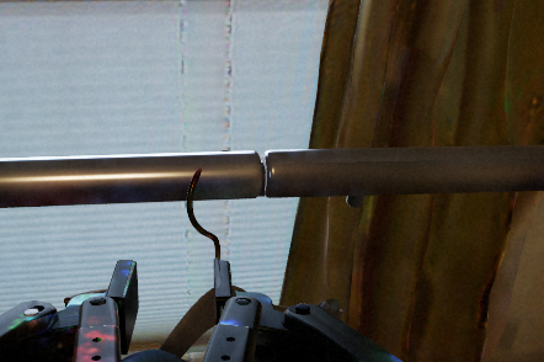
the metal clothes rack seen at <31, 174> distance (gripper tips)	79 mm
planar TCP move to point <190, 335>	5 mm to the right, 51 mm down
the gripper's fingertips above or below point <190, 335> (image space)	above
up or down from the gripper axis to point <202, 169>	up
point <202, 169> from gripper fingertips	53 mm
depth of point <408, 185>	239 mm
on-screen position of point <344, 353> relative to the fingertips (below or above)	below
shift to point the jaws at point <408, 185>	106 mm to the right, 32 mm up
